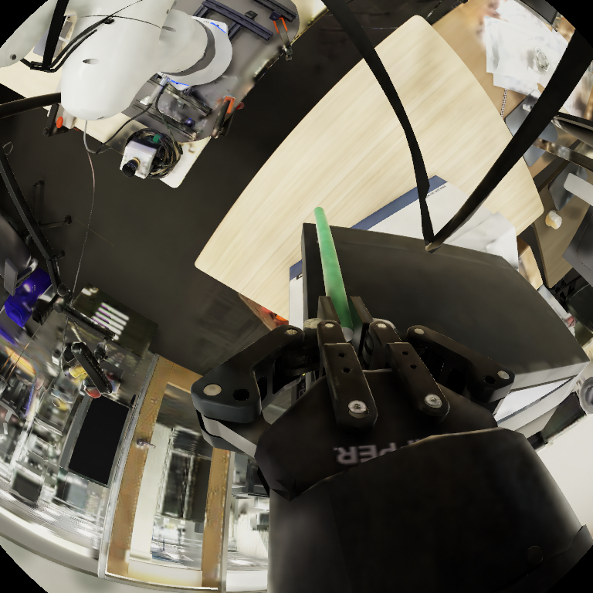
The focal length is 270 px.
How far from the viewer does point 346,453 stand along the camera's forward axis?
6.2cm

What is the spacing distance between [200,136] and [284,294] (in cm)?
52.2

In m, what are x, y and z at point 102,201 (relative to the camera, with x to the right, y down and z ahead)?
(-1.258, -0.618, 1.331)

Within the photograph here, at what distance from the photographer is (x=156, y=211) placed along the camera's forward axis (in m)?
1.420

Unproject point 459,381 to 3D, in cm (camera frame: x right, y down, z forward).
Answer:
(7.9, 4.1, 10.7)

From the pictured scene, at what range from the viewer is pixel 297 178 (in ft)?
1.960

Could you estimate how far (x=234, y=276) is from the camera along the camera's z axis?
78.2 cm

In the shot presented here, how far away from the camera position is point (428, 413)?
2.67 inches

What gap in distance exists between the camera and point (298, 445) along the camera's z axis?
0.065 metres

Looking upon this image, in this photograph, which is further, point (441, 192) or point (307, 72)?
point (307, 72)

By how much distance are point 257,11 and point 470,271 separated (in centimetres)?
68.0

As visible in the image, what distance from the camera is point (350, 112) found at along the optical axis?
0.490 meters

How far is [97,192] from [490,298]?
6.373ft

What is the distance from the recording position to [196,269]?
1713 mm

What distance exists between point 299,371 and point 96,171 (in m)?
1.830

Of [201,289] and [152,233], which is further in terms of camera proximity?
[201,289]

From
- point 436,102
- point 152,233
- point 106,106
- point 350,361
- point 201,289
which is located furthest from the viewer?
point 201,289
